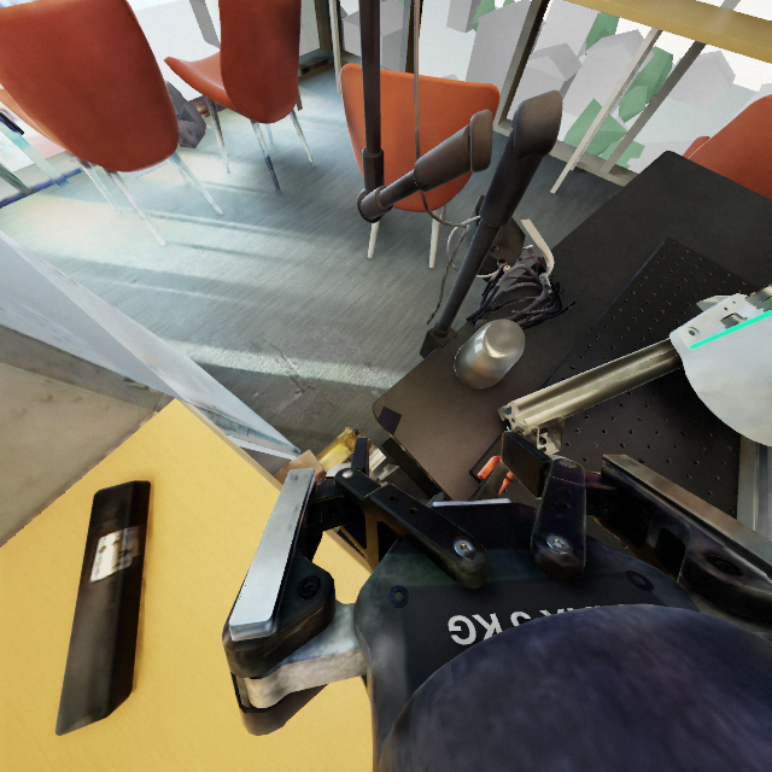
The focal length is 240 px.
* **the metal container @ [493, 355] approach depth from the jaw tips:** 5.1 in
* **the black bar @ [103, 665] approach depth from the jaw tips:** 0.4 in
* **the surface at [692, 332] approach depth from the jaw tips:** 5.7 in
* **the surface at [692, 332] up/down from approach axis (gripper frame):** 2.8 in up
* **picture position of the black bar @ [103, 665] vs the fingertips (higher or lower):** lower
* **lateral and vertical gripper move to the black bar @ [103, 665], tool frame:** 11.4 in left / 8.8 in down
